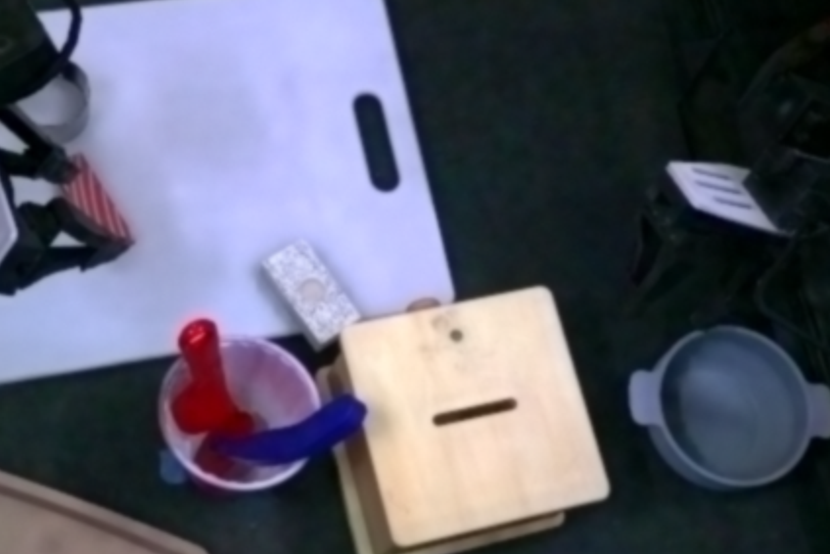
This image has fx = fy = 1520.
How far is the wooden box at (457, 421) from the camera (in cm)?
108.2
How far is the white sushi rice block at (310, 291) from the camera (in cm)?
107.4
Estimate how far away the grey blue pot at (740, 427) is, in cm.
106.4
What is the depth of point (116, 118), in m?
1.114
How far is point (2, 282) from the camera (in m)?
0.808
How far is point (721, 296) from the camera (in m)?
1.056
